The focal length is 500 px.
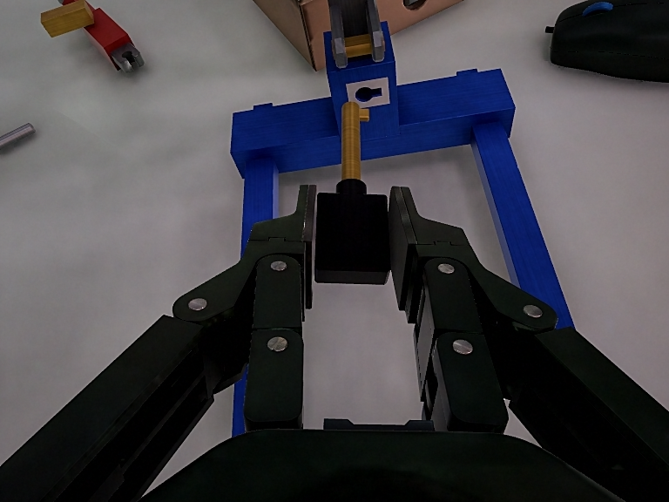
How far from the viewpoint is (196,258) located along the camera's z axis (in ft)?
0.952

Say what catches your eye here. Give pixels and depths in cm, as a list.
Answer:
- ram (117, 51): 39.0 cm
- key (350, 237): 16.0 cm
- grey forked bar (361, 30): 22.0 cm

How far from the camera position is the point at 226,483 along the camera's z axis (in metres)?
0.068

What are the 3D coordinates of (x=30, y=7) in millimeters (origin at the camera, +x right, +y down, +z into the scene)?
(-296, -237, 484)

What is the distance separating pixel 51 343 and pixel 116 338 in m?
0.038

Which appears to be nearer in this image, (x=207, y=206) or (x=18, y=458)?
(x=18, y=458)

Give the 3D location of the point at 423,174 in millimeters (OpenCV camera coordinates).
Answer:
(53, -46, 298)

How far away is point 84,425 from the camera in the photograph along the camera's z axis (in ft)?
0.255

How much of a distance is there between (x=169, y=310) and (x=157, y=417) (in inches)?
7.51

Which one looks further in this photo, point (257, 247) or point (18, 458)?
point (257, 247)

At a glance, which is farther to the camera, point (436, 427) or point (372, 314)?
point (372, 314)

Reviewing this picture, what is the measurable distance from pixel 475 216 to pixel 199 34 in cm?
28.5

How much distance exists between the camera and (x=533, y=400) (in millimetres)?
108

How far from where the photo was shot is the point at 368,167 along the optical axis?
1.008ft

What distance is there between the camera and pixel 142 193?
325 mm

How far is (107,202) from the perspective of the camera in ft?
1.069

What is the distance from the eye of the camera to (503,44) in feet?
1.145

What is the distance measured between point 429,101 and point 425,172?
4.6 centimetres
